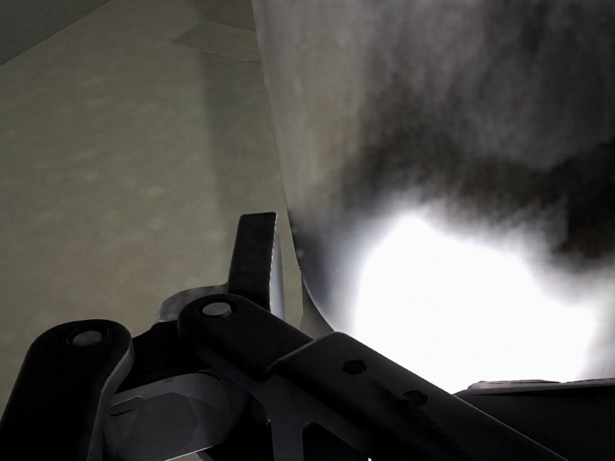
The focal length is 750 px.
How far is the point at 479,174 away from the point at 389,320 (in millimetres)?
36

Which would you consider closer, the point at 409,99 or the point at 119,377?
the point at 409,99

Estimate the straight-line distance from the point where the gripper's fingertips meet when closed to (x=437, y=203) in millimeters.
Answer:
82

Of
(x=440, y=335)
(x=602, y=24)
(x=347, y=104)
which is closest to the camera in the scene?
(x=602, y=24)

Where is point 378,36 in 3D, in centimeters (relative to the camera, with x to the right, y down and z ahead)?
(0.8, -2.1, 8.0)

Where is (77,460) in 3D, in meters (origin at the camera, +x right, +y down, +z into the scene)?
(-0.026, 0.026, 0.085)

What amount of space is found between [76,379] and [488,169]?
0.194 ft

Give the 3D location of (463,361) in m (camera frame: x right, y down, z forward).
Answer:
(0.024, 0.020, 0.113)

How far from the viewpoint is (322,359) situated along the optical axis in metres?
0.09

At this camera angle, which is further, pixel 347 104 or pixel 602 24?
pixel 347 104

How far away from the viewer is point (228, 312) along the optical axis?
114 mm

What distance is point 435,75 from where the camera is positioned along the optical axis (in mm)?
79

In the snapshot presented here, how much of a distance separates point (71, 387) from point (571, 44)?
0.07 meters

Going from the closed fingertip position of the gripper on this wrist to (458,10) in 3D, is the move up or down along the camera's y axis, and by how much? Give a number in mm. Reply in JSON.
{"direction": "up", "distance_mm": 19}

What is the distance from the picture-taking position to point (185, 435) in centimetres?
11.5

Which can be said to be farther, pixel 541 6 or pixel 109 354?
pixel 109 354

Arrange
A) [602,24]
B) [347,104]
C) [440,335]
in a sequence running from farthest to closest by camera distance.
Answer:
1. [440,335]
2. [347,104]
3. [602,24]

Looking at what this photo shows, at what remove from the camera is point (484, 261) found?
0.314 ft

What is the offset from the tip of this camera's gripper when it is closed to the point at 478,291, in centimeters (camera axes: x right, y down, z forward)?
(-1.4, 1.0, -7.1)

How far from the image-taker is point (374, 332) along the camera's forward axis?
12.0cm

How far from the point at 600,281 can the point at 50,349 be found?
0.07 metres

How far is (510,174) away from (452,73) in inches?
0.56

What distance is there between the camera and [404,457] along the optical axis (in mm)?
79

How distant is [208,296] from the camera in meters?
0.12

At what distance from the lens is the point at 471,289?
100 millimetres
